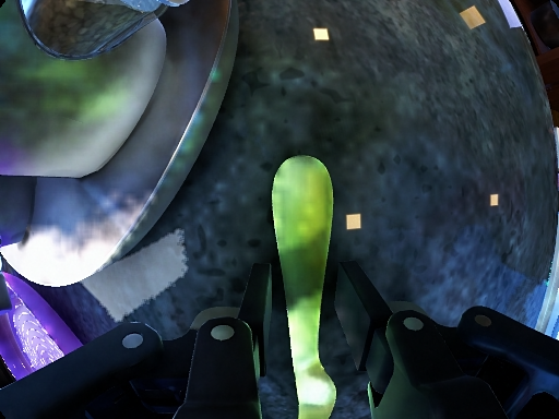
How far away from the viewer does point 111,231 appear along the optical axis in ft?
0.205

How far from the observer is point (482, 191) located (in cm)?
8.6

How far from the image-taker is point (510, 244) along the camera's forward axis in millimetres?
89

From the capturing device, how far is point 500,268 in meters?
0.091

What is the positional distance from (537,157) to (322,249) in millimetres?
156

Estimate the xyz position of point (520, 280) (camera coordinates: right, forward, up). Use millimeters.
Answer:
(156, 92, -46)

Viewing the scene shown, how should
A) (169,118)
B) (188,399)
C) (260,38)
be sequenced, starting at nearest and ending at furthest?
(188,399), (169,118), (260,38)

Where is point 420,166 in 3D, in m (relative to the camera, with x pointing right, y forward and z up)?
(0.059, 0.086, 0.018)

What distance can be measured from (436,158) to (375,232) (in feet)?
0.141

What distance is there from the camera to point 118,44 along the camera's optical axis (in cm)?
3.4

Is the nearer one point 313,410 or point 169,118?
point 169,118

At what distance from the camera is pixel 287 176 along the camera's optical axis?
8.1cm

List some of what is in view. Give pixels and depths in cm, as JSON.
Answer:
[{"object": "plastic knife", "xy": [310, 211], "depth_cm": 8.2}]

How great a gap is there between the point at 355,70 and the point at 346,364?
0.133 m

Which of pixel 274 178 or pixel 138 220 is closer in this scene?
pixel 138 220

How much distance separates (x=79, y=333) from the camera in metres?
0.096

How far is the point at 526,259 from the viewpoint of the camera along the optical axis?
9.0 cm

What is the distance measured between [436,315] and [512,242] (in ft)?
0.216
